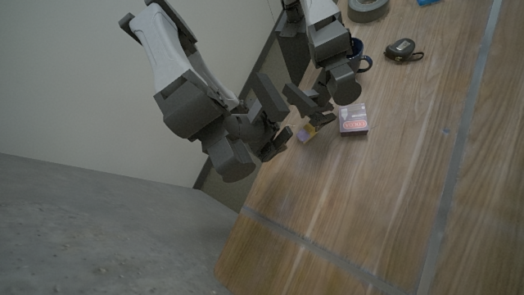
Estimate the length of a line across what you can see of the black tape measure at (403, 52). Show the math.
Real size ≈ 7.1 cm
Edge pixels: (402, 38), (404, 62)
Size in the image = √((404 - 402)² + (62 - 38)²) = 24 px
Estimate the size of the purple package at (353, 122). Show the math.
Real size ≈ 9.4 cm
Edge pixels: (352, 105), (354, 135)
Size in the image = √((354 - 352)² + (135 - 105)²) = 30 px
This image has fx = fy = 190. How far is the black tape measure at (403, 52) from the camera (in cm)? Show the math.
Distance from the camera = focal length × real size / size in the image = 190 × 7.1 / 24 = 56.2 cm
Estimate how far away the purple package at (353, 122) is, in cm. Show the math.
Distance from the camera = focal length × real size / size in the image = 190 × 9.4 / 30 = 59.5 cm
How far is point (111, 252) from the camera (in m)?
0.493
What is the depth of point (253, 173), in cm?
164.1
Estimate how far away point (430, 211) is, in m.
0.468
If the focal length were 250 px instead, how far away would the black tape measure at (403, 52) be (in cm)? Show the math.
Distance from the camera = focal length × real size / size in the image = 250 × 7.1 / 24 = 74.0 cm
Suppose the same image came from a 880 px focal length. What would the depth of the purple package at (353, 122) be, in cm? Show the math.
Distance from the camera = focal length × real size / size in the image = 880 × 9.4 / 30 = 275.7 cm
